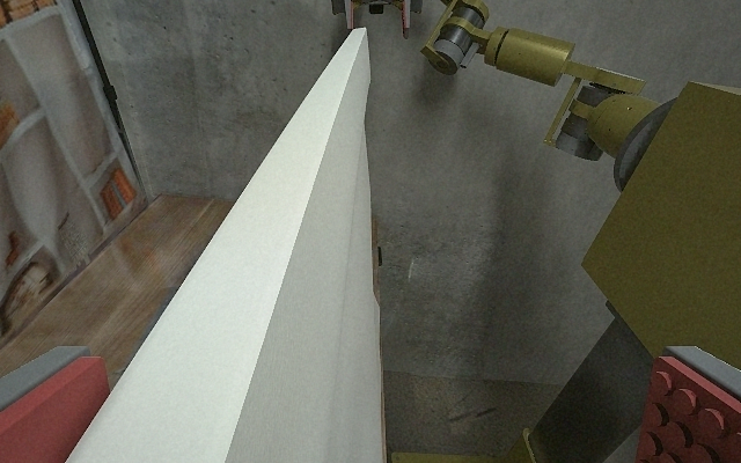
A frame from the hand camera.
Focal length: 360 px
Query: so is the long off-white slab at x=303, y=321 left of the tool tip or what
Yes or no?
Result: yes
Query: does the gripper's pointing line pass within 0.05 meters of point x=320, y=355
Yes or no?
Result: yes
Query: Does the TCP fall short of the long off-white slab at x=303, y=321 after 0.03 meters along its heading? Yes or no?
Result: no
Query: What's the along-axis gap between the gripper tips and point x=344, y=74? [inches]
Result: 8 inches in the pointing direction.
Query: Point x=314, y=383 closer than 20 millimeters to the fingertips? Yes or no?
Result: no
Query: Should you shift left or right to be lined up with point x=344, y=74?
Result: Left, as far as I can tell.
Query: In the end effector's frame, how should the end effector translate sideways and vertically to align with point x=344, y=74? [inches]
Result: Move 1 inch left and 4 inches up.
